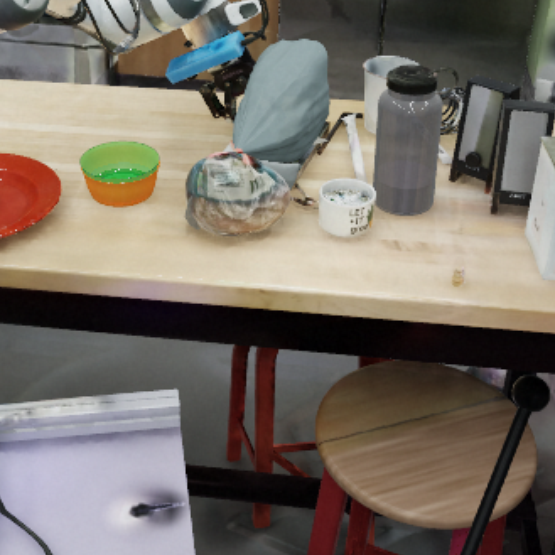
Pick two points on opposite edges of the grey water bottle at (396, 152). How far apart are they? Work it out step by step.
Real span: about 9.1 cm
Edge pixels: (374, 150), (438, 156)
Span in pixels = sqrt((438 - 374)^2 + (156 - 150)^2) = 64 px
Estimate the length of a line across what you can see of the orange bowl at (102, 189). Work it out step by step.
Real span: about 9.8 cm
Edge pixels: (89, 192), (155, 181)
Span in pixels = sqrt((155 - 89)^2 + (192 - 181)^2) = 67 px
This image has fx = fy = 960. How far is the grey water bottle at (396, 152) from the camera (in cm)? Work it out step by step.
Distance from the camera = focal length * real span / span in pixels = 960 * 9.1 / 64 = 136.5 cm
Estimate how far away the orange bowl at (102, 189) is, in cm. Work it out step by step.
Distance from the camera = focal length * real span / span in pixels = 960 * 9.8 / 67 = 140.4 cm
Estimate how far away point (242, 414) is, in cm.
220.4
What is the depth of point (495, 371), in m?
2.052
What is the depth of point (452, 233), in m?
1.375
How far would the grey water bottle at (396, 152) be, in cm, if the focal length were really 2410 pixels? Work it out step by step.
Distance from the camera = focal length * real span / span in pixels = 2410 * 9.1 / 64 = 342.7 cm
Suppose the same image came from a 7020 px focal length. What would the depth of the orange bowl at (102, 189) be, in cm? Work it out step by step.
Distance from the camera = focal length * real span / span in pixels = 7020 * 9.8 / 67 = 1026.8 cm
